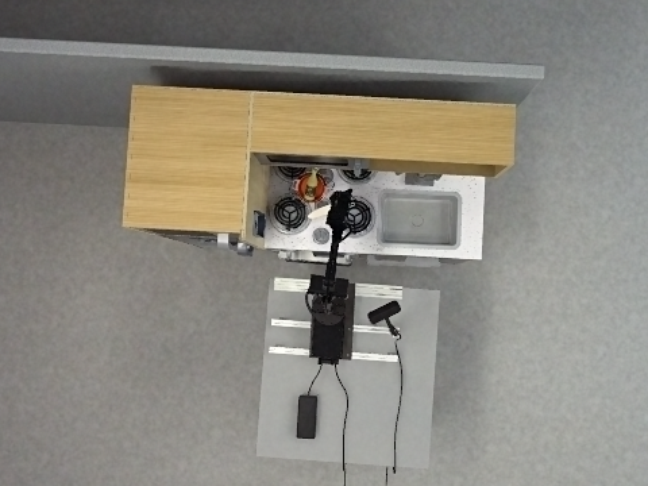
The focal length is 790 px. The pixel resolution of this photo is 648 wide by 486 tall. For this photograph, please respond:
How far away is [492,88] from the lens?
2198 millimetres

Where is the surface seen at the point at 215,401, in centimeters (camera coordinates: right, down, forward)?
(-42.2, 61.6, 307.2)

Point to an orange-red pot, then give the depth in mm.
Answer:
[323,191], 2479 mm

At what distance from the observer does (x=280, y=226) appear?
2.487 m

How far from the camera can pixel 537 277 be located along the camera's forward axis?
10.020 feet

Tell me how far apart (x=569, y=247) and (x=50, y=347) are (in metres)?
2.065

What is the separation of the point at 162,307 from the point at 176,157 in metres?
1.168

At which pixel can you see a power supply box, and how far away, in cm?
[309, 425], 242.1 cm

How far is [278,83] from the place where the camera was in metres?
2.283

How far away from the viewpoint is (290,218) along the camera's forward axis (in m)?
2.488

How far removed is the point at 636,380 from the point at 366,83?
1.670m

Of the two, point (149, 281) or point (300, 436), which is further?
point (149, 281)

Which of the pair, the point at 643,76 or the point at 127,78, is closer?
the point at 127,78

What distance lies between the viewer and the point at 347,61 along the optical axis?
2.092 m

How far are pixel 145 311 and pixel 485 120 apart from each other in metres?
1.652

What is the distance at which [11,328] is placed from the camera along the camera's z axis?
311.8 cm

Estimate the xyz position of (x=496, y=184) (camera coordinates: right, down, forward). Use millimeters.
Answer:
(678, -231, 3082)

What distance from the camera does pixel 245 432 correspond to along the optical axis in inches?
120.51
